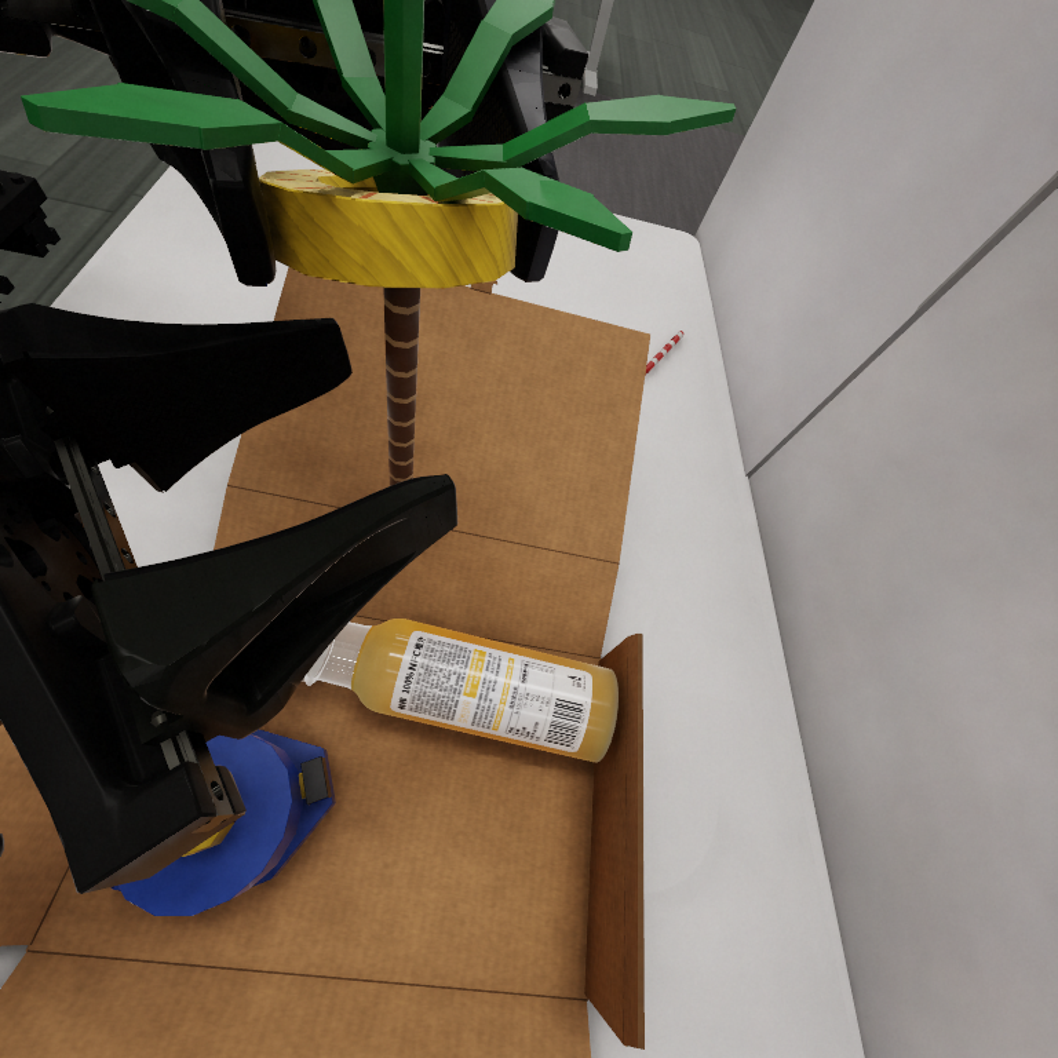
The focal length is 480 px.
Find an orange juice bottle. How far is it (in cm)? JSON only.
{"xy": [467, 689], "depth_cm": 25.5}
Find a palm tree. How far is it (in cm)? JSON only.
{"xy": [197, 124], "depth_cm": 5.7}
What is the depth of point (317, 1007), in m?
0.22
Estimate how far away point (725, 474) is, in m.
0.44
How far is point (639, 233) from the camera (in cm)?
61.6
